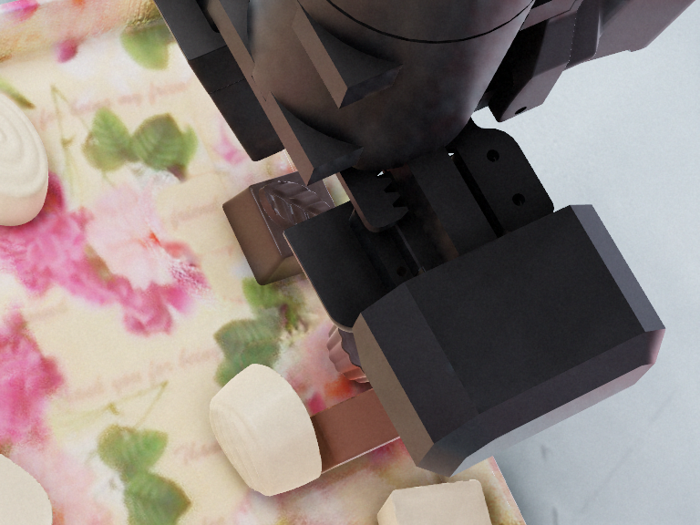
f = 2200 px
What distance separates the spot at pixel [138, 62] from the camera?
A) 128.0 centimeters
B) 61.3 centimeters
B)
What distance separates the spot at pixel [425, 485] from the camera?
A) 59.7 centimeters
B) 534.5 centimeters
C) 123.9 centimeters
D) 257.4 centimeters
A)
What distance separates the spot at pixel [360, 24] from the camera?
A) 173.6 centimeters
B) 87.0 centimeters
C) 43.6 centimeters
D) 346.4 centimeters
C)
